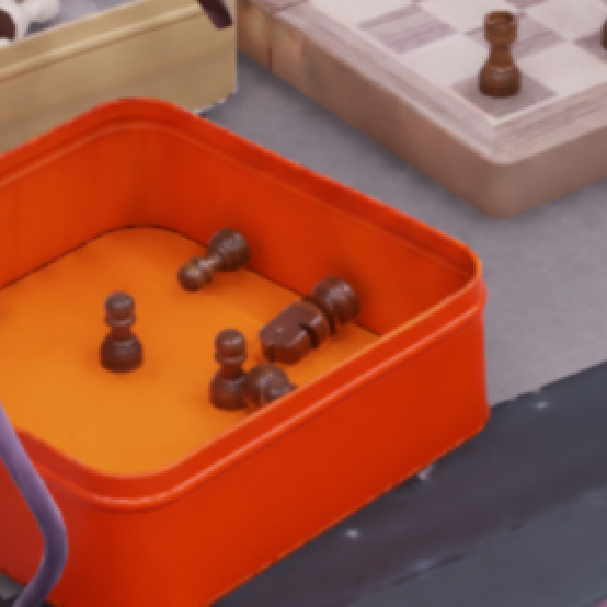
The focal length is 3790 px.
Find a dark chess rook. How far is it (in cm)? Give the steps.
Pixel: (498, 79)
Edges: (499, 10), (499, 98)
Size in pixels = 98 - 10 = 88 px
Actual size ≈ 3.4 cm
Depth = focal length * actual size / size in pixels = 3790 * 3.4 / 88 = 146.4 cm
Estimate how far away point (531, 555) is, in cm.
124.4
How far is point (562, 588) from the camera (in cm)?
122.4
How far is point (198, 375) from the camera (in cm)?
133.9
